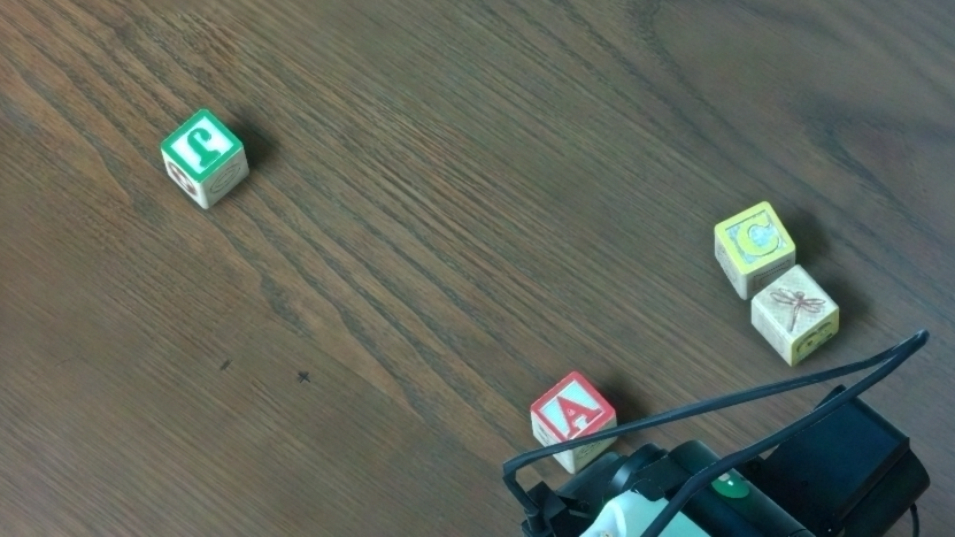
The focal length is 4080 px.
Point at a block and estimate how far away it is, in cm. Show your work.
Pixel: (193, 152)
Edge pixels: (176, 130), (233, 187)
Size in pixels = √((233 - 176)² + (187 - 130)²) = 81 px
Actual size ≈ 4.2 cm
Distance = focal length × actual size / size in pixels = 4080 × 4.2 / 81 = 211.6 cm
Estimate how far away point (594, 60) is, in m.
2.035
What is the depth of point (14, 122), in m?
2.035
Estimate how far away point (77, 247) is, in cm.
200.1
